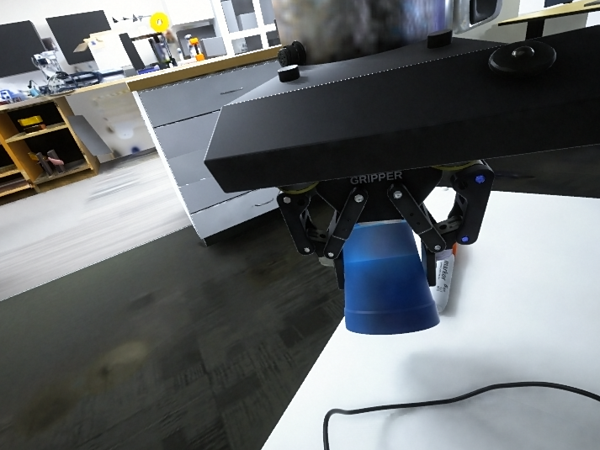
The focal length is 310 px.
In the comparison between the point at (459, 447) and the black usb cable at (597, 398), the closer to the camera is the black usb cable at (597, 398).
Looking through the camera, the point at (108, 385) is about 106.8 centimetres away.
The estimated depth of the point at (168, 240) from the camera is 189.3 centimetres.
The camera sees the point at (447, 176) at a depth of 20.3 centimetres.
The range from the camera to the point at (533, 131) is 9.3 centimetres.
